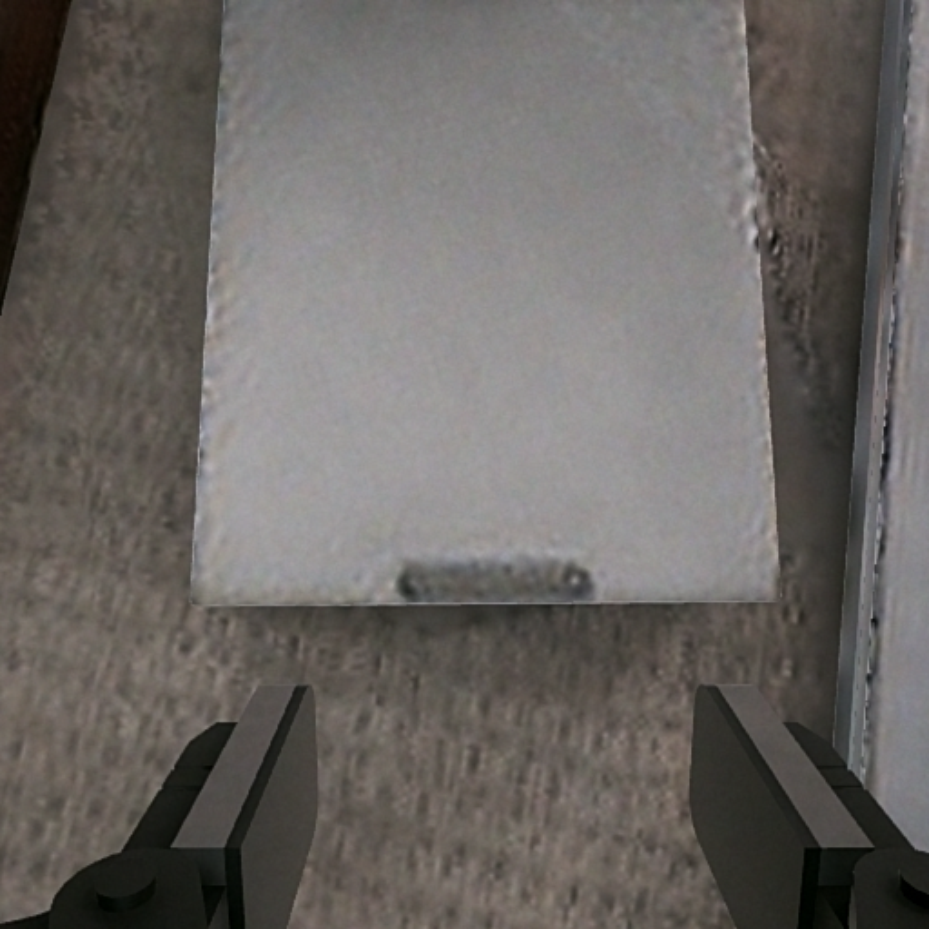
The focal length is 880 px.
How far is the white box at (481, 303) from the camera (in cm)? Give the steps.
Physical size ≈ 9.2 cm
Endpoints: (206, 303), (761, 303)
Apparent size = 761 - 206 = 555 px
Depth = focal length · physical size / apparent size = 880 · 9.2 / 555 = 14.6 cm
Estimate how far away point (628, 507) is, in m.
0.141
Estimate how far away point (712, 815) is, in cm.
11.2
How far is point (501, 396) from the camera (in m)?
0.141
